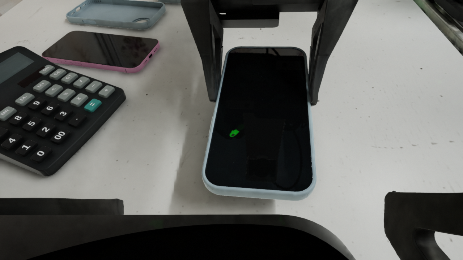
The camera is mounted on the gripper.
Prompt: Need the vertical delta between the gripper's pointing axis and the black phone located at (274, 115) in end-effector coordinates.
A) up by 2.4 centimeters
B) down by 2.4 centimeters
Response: A

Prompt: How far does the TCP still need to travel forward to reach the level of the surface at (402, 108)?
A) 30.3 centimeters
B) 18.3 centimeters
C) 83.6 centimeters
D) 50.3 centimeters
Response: B

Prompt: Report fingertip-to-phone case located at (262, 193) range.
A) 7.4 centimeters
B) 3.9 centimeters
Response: A

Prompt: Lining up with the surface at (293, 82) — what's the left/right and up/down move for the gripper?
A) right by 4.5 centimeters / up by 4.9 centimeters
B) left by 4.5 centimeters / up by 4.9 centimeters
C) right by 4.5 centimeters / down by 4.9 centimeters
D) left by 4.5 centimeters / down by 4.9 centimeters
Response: A

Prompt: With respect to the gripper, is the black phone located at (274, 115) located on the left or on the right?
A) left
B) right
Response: B

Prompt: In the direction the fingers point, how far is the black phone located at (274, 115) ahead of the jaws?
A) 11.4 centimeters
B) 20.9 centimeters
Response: A

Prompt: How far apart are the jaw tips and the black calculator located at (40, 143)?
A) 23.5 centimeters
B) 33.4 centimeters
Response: A

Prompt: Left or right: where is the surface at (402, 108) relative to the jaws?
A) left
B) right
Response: B

